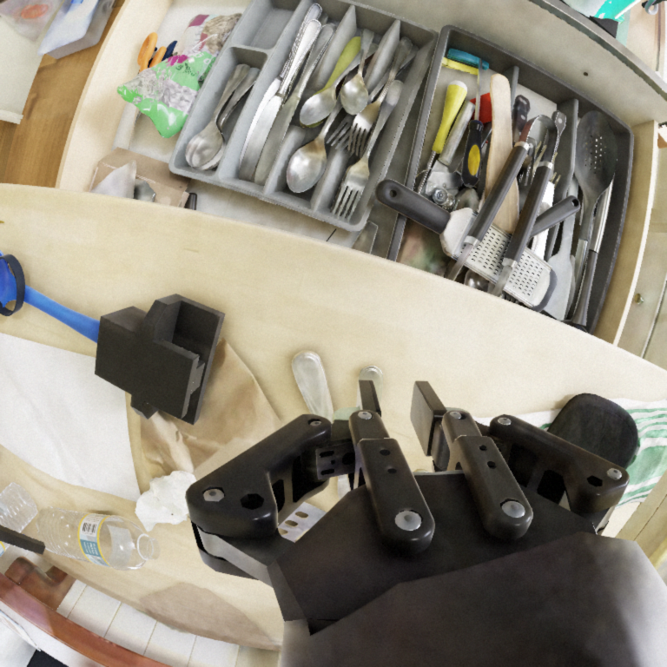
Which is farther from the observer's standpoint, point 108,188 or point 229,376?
point 108,188

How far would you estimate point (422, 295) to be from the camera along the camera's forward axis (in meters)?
0.248

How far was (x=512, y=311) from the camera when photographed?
9.83 inches

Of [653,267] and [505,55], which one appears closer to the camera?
[505,55]

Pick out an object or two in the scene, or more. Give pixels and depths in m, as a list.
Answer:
- grater (408, 204): 0.344 m
- knife (259, 133): 0.364 m
- dark kitchen utensil (582, 307): 0.385 m

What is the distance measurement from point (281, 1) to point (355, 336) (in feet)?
1.549

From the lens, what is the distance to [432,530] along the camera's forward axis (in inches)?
2.41

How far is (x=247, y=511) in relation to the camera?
0.069 metres

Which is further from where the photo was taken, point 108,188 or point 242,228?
point 108,188

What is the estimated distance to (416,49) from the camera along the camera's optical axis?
0.335 metres

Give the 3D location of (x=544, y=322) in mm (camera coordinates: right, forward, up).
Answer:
(180, 252, 9)

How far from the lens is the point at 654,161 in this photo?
286 mm

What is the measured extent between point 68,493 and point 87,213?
0.356 m

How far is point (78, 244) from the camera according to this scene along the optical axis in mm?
237

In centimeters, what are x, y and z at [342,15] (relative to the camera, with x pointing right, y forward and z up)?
(1.2, 31.5, 42.7)

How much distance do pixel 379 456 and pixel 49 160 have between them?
177.8cm

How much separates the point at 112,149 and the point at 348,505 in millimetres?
545

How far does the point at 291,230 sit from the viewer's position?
0.413 m
